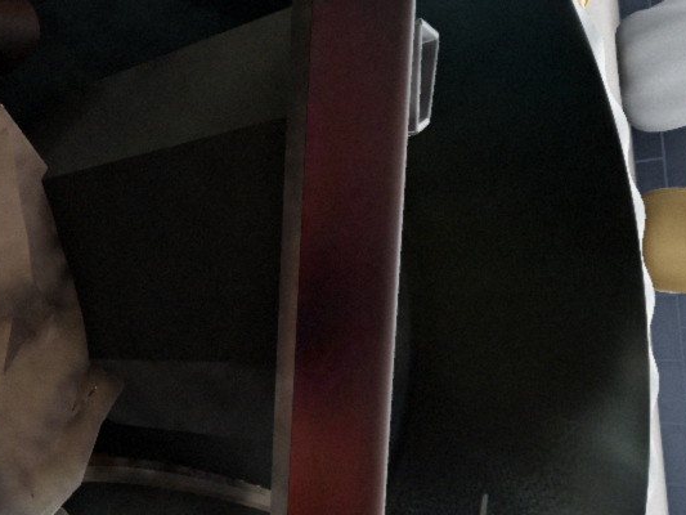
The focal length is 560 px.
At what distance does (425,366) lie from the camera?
24.5 centimetres

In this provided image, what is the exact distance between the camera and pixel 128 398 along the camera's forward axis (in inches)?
5.02

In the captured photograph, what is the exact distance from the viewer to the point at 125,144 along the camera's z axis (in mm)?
103

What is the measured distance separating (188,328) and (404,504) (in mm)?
162

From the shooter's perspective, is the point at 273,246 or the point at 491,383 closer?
the point at 273,246

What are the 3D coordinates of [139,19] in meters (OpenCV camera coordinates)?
(-0.060, -0.070, 0.164)

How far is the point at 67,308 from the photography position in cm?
10.8

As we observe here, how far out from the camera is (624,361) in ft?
0.719

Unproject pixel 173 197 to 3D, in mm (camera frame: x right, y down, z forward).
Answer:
(-29, -10, 94)

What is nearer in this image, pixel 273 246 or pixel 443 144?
pixel 273 246

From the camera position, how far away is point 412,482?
22.8cm

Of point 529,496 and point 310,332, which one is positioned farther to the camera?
point 529,496

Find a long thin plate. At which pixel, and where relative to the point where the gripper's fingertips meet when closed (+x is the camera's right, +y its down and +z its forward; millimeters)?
[324, 298], offset (0, -46, -50)

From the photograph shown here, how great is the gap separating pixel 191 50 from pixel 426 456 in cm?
18.2

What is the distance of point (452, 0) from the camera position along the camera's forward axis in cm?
18.9

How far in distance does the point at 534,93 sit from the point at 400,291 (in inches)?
3.73

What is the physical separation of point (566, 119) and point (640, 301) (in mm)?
76

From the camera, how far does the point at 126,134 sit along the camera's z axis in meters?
0.106
